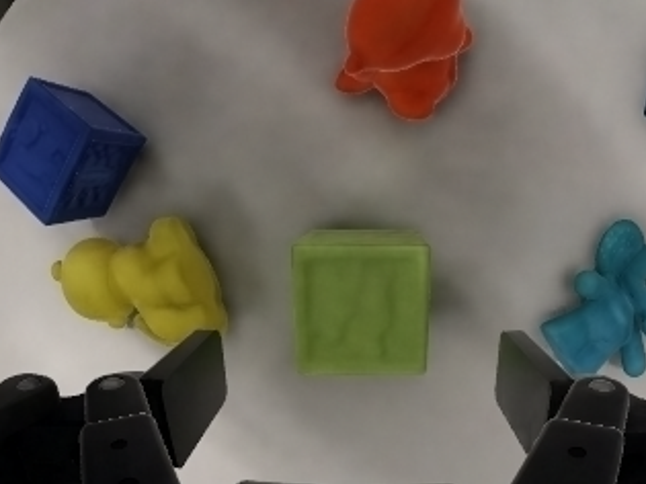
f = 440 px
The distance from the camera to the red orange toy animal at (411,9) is 5.1 in.
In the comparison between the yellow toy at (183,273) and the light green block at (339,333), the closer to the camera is the light green block.
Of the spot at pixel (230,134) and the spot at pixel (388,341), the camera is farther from the spot at pixel (230,134).
